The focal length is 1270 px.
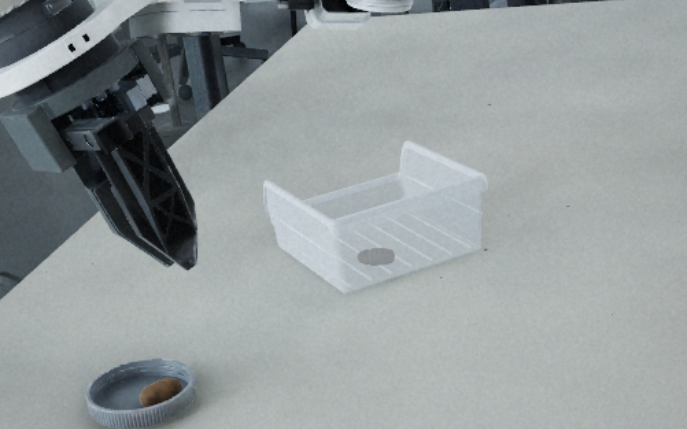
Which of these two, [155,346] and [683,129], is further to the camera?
[683,129]

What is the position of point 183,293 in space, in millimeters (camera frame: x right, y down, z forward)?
(-89, 44, 708)

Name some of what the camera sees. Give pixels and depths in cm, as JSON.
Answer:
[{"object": "translucent box", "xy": [414, 239], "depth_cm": 68.4}]

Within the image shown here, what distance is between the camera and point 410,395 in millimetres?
569

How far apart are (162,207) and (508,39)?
0.671 meters

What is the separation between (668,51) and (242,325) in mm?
539

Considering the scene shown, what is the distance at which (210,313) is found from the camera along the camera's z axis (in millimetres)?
679

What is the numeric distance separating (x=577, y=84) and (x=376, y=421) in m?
0.508

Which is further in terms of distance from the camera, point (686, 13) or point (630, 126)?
point (686, 13)

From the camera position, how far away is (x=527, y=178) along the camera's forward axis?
2.650ft

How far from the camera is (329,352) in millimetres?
618

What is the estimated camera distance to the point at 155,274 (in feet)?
2.425

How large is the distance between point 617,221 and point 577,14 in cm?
52.9

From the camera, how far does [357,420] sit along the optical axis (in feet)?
1.821

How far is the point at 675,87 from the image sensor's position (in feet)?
3.119

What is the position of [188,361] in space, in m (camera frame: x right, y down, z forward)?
(-0.077, 0.073, 0.630)

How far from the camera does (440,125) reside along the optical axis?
937mm

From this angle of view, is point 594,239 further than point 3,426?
Yes
